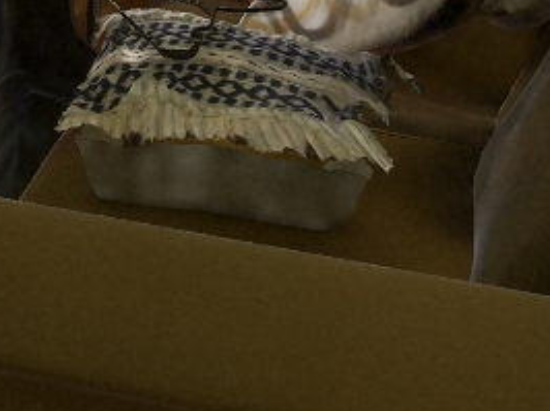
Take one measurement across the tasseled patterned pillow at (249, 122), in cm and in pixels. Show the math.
Actual size ≈ 39.8 cm
Endpoints: (74, 98), (378, 140)
Apparent size = sqrt((378 - 74)^2 + (140 - 98)^2) = 307 px
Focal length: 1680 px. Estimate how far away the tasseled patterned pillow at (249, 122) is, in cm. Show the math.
Distance from the camera = focal length * actual size / apparent size = 1680 * 39.8 / 307 = 217.8 cm
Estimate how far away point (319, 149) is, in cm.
200.9
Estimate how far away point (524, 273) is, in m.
1.703
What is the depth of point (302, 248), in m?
2.066
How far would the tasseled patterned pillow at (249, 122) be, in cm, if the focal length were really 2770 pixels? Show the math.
Distance from the camera = focal length * actual size / apparent size = 2770 * 39.8 / 307 = 359.1 cm
